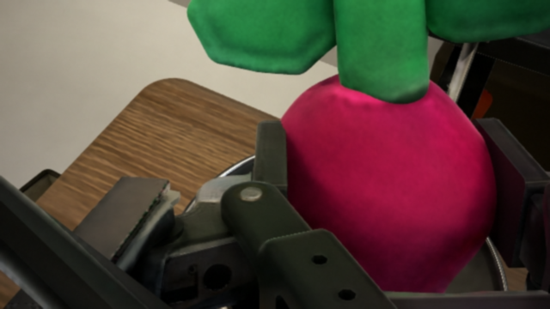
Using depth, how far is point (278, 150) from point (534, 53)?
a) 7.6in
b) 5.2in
a

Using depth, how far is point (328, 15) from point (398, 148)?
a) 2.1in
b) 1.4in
b

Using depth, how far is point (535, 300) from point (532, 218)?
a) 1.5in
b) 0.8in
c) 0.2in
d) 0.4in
a

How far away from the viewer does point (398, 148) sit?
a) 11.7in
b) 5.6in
b

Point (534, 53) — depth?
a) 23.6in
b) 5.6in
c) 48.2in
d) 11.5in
d

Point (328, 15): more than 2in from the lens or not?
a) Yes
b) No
a

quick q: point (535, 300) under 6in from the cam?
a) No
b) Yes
b

